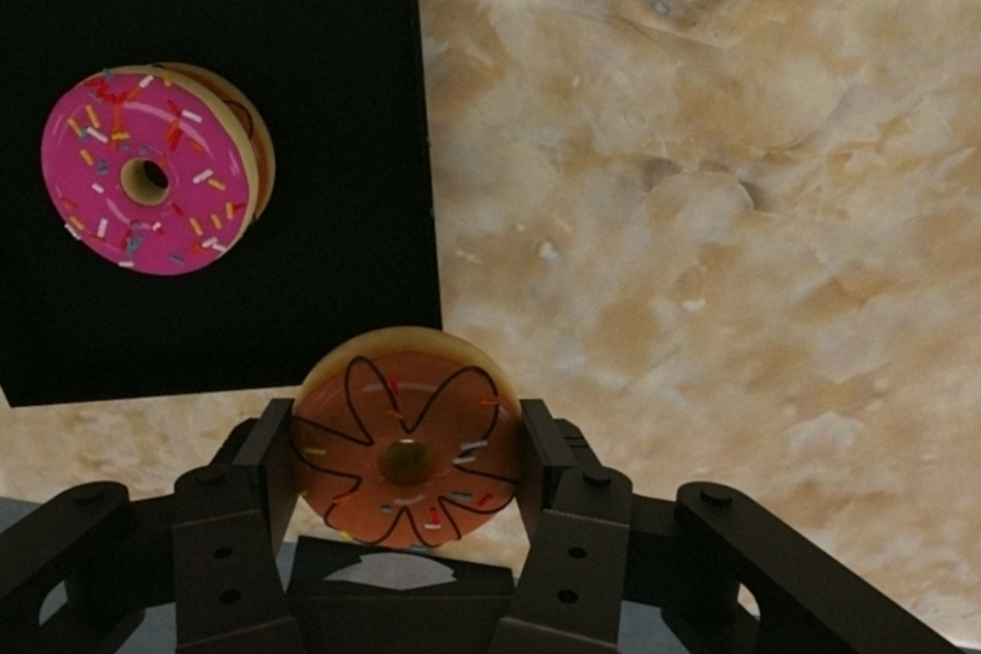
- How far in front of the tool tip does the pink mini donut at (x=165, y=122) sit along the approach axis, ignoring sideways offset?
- Estimated 2.9 centimetres.
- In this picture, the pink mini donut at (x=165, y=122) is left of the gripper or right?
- Easy: left.
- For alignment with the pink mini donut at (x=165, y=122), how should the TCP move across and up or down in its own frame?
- The gripper should go 6.0 centimetres to the left and 7.3 centimetres up.
